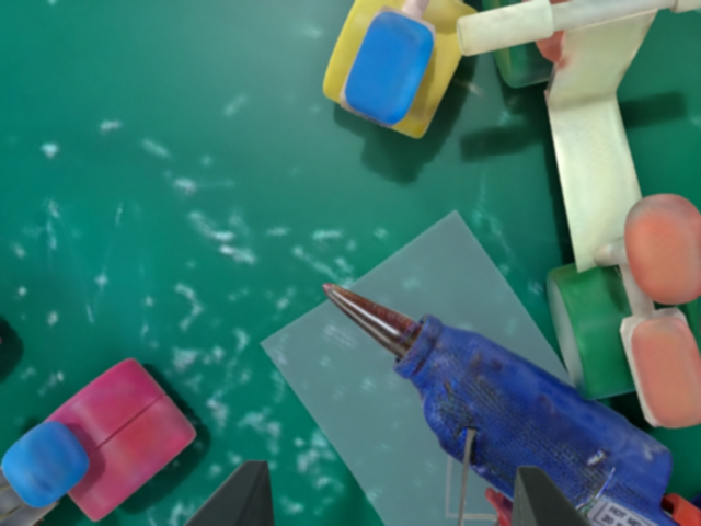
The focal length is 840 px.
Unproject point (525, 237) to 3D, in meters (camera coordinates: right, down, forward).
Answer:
(0.045, -0.007, 0.215)

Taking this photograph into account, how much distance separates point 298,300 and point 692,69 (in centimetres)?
11.5

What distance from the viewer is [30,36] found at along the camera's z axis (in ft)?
0.720

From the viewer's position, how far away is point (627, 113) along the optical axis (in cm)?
21.1

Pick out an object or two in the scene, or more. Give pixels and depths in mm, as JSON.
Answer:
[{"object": "toy scooter", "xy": [131, 435], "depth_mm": 195}]

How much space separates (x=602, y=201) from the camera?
0.629 feet

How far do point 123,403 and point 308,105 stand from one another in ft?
0.284

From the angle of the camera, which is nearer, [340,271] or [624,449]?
[624,449]

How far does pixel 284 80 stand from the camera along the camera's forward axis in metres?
0.216

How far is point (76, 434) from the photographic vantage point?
19.3cm

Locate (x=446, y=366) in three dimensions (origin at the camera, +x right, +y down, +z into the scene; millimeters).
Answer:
(22, 24, 195)

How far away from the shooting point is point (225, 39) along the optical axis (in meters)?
0.216

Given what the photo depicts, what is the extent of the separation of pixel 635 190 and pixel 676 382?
0.148ft

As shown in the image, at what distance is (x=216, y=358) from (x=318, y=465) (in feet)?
0.128

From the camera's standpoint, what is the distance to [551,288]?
20.1 cm

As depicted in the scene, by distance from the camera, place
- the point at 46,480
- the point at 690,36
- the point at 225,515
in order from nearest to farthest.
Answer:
the point at 225,515
the point at 46,480
the point at 690,36

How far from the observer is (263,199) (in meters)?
0.219

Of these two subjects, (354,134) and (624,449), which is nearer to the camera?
(624,449)
